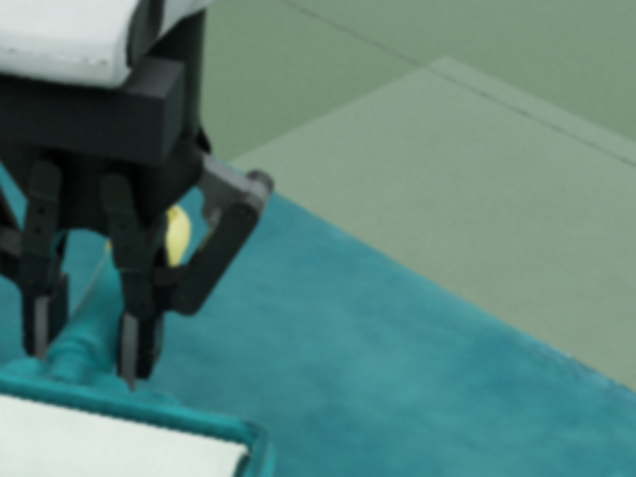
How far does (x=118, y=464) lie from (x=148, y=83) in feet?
0.456

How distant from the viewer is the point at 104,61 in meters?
0.566

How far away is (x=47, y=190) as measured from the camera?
2.221ft

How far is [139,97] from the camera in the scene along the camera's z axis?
58.0 cm

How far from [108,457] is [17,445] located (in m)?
0.033

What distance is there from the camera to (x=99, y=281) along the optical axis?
0.751 m

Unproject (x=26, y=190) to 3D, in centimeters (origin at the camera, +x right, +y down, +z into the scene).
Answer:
(-10.9, -1.8, 69.0)

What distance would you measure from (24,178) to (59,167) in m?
0.022

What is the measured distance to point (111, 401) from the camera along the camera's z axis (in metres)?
0.673

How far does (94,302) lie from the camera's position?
0.736m

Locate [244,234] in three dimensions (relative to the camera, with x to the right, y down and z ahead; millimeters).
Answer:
(-27, -1, 679)

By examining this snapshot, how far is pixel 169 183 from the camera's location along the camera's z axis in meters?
0.675

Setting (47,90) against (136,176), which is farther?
(136,176)

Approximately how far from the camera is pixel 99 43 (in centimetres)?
56.4

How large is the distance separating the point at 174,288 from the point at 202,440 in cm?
7.6
